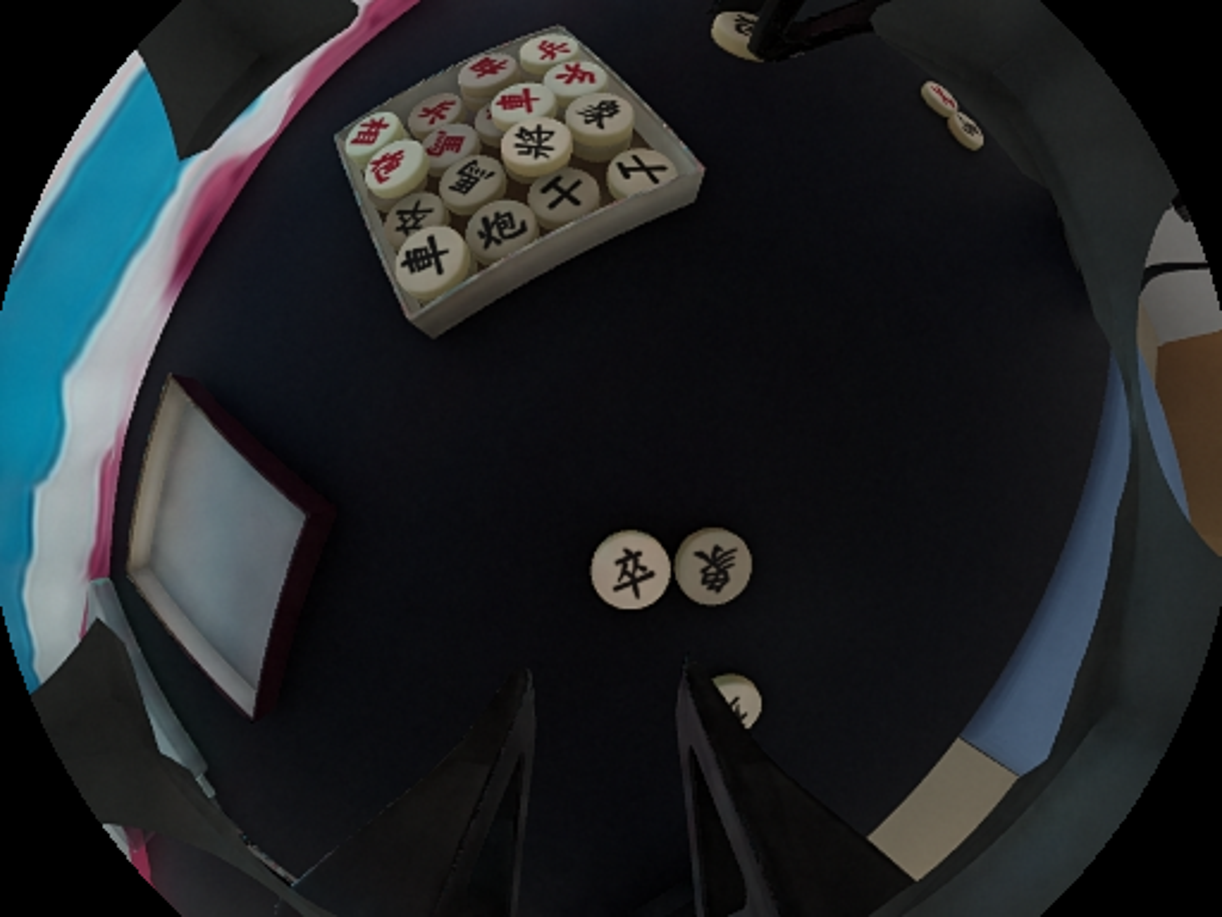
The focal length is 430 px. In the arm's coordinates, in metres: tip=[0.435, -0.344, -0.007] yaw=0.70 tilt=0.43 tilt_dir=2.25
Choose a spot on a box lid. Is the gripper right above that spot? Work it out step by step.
Box lid: at (223, 514)
Where the gripper would land: (606, 608)
Error right in the image ≈ -0.181 m
Error up in the image ≈ 0.024 m
Image right, in the arm's axes = (cos(yaw), sin(yaw)) = (cos(0.70), sin(0.70)) = (0.765, 0.644)
Image up, in the arm's axes = (-sin(yaw), cos(yaw)) = (-0.644, 0.765)
Move = error right × image right + error up × image up = -0.181 × (0.765, 0.644) + 0.024 × (-0.644, 0.765) = (-0.154, -0.098) m
Target = tip + move = (0.435, -0.344) + (-0.154, -0.098) = (0.281, -0.442) m
Distance to move = √((-0.154)² + (-0.098)²) = 0.183 m
Lined up (within 0.02 m)? 0.183 ≥ 0.02, so no
